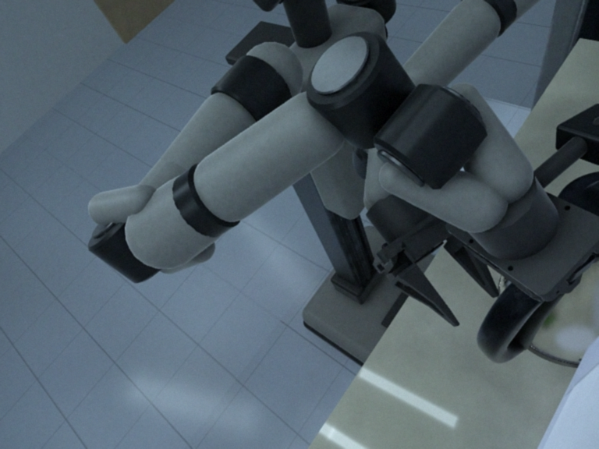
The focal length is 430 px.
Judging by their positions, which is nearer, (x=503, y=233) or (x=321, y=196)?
(x=503, y=233)

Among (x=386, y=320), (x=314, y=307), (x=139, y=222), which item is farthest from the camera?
(x=314, y=307)

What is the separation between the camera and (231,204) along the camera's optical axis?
1.121ft

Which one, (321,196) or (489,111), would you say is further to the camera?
(321,196)

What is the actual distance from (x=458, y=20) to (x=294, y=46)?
26.8 centimetres

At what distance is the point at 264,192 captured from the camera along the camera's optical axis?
33.7cm

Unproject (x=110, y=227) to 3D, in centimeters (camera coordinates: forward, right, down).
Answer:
(41.5, -18.4, 0.3)

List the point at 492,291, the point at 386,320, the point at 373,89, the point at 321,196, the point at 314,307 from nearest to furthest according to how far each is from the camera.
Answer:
the point at 373,89
the point at 492,291
the point at 321,196
the point at 386,320
the point at 314,307

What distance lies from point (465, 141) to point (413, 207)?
0.182 metres

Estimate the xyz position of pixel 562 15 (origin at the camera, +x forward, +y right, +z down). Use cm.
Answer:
(126.3, 77.9, -61.8)

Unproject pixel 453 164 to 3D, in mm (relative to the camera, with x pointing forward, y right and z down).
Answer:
(266, 96, -37)

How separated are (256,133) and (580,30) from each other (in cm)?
138.1

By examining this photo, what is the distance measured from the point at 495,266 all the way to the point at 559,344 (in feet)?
0.653

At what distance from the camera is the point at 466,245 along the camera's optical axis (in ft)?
1.141

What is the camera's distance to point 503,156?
268 mm

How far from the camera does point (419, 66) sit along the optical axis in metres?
0.480

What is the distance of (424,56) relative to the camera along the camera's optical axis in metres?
0.482

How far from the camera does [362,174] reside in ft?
1.624

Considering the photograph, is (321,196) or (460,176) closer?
(460,176)

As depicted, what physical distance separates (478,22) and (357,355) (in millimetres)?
1207

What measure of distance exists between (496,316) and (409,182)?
18.5 centimetres

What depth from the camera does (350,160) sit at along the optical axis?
32.21 inches

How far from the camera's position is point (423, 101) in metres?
0.264
